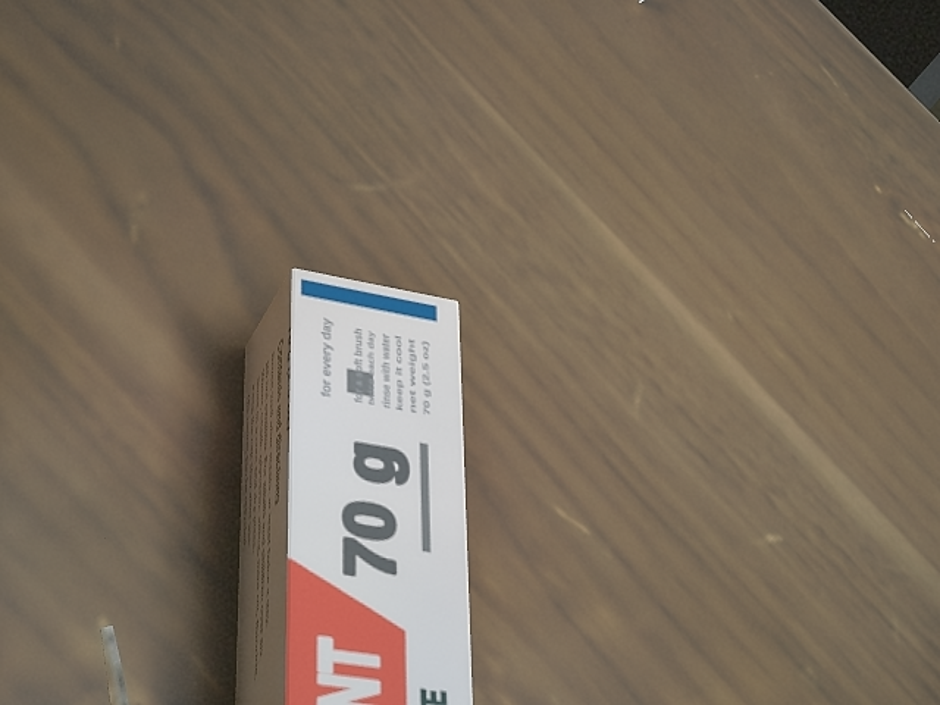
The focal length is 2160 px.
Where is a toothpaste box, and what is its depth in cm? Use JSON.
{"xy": [388, 445], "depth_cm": 39.1}
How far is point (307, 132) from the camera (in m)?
0.461
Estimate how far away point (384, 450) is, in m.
0.390
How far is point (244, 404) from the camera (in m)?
0.417
